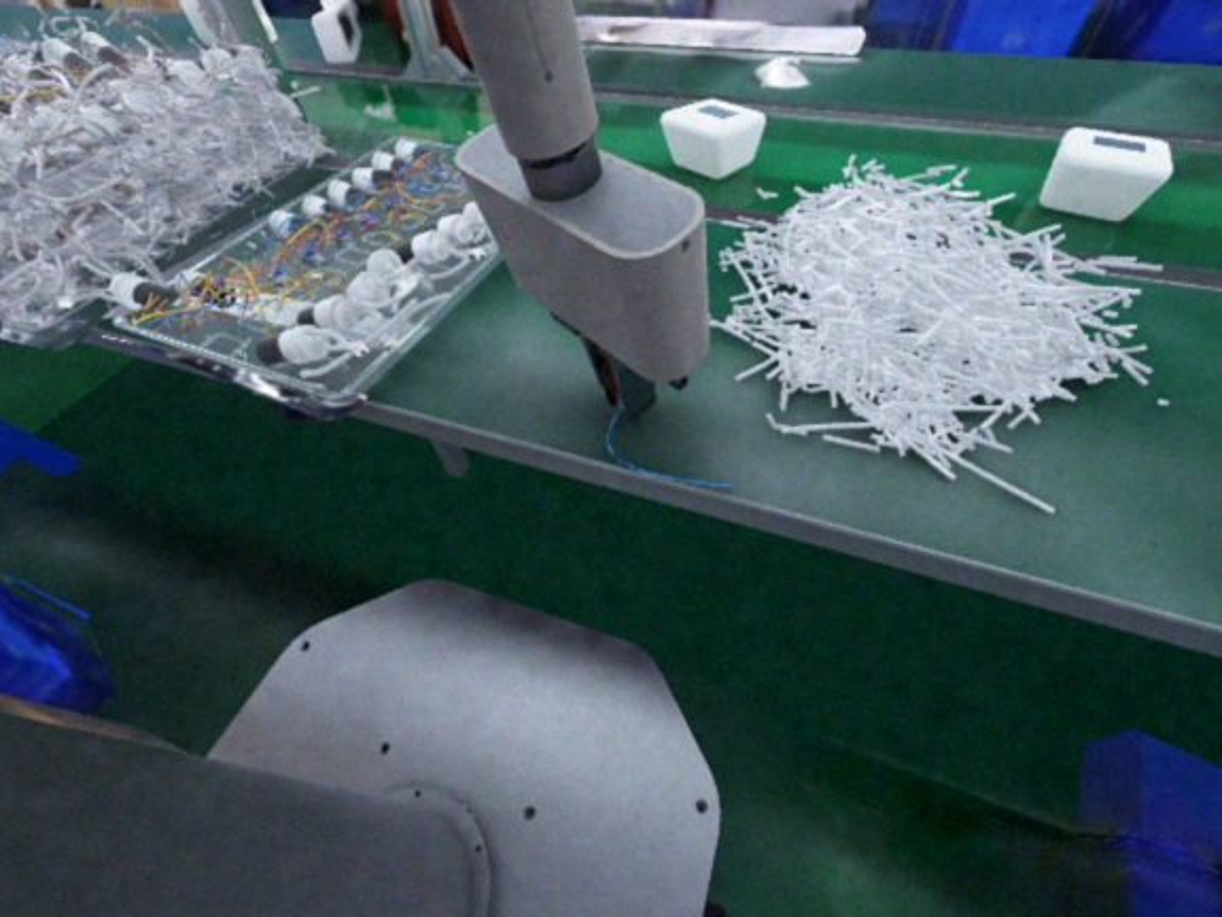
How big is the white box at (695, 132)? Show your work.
Physical span ≈ 12.5 cm
Edge pixels: (661, 123), (756, 150)
Apparent span = √((756 − 661)² + (150 − 123)²) = 99 px
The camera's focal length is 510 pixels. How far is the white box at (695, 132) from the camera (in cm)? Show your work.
Depth = focal length × physical span / apparent span = 510 × 12.5 / 99 = 64.4 cm
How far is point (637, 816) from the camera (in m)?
0.543
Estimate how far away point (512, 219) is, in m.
0.256
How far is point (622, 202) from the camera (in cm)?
22.0
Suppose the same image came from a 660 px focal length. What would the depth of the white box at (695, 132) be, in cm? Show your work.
Depth = focal length × physical span / apparent span = 660 × 12.5 / 99 = 83.3 cm
